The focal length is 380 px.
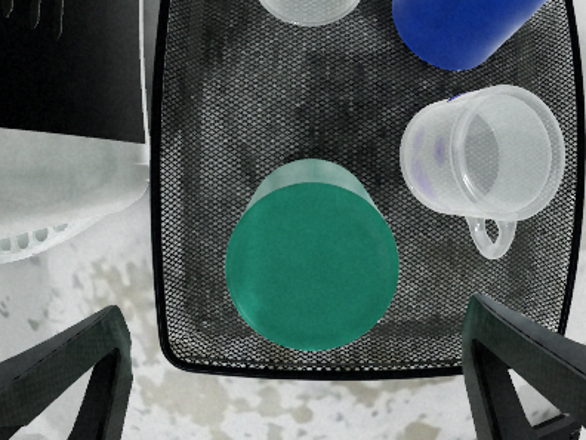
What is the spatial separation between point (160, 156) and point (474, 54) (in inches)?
7.53

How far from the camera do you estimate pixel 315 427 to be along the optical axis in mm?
259

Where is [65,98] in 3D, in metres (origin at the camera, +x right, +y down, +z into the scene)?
(-0.100, -0.053, 0.140)

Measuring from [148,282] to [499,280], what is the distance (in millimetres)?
247

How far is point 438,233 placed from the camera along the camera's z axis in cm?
23.6

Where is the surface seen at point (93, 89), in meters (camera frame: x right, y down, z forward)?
(-0.100, -0.065, 0.164)

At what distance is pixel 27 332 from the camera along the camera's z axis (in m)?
0.262

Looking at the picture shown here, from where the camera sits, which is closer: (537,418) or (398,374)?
(398,374)

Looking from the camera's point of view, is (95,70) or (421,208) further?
(421,208)

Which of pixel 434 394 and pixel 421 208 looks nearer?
pixel 421 208

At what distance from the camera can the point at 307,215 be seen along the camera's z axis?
118mm

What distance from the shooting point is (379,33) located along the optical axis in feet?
0.726

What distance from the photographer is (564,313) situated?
0.203 meters

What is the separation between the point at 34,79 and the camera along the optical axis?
117mm

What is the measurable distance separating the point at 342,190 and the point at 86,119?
0.418ft

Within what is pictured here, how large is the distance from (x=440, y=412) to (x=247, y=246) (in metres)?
0.234

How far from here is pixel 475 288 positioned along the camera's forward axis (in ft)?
0.787
